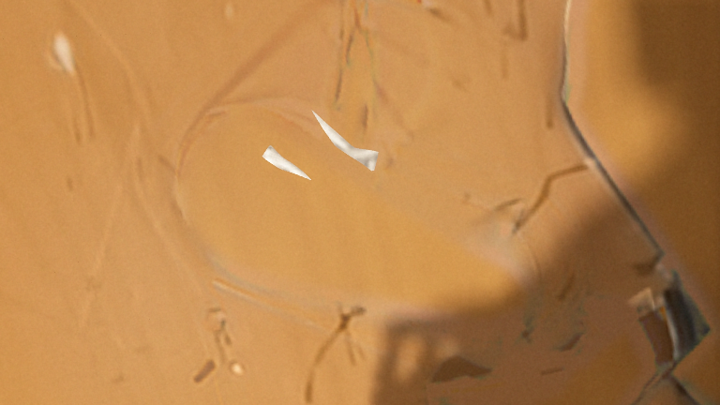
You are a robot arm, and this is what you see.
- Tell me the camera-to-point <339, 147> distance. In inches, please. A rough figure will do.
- 8 inches
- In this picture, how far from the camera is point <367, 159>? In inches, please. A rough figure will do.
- 8 inches
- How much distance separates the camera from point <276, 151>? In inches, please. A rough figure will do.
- 8 inches
